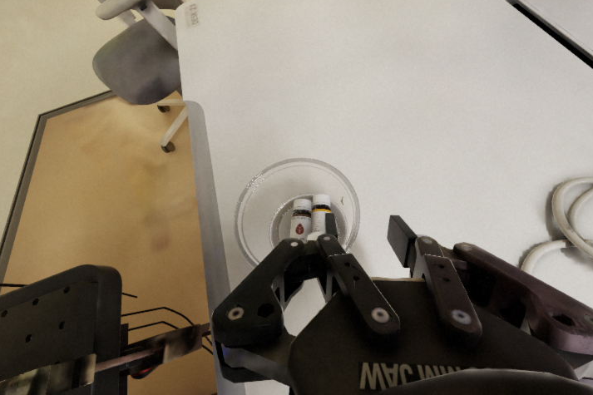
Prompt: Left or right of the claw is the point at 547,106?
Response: right

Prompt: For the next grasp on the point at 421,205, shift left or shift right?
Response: right

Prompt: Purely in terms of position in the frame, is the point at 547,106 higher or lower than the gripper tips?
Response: higher

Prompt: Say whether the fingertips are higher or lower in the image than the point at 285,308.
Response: higher

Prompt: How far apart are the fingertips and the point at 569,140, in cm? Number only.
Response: 31.3

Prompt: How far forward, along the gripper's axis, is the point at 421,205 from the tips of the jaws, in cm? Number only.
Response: 9.1

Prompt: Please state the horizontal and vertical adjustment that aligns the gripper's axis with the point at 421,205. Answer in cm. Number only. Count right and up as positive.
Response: [9.1, -1.9]

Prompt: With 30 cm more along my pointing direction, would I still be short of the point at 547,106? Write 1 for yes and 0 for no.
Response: 0

